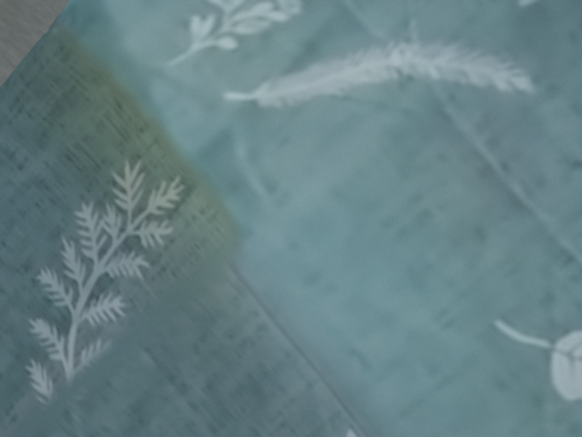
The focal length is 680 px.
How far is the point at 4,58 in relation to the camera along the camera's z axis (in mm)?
2085

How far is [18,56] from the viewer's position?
7.116 feet

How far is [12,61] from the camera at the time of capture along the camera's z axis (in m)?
2.117

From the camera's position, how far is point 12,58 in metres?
2.127

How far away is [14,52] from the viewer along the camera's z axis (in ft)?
7.109

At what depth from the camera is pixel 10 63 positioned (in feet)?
6.875

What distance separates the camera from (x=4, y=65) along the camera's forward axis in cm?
206.0

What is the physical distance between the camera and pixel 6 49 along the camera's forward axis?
213.7 centimetres

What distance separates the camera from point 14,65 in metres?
2.108
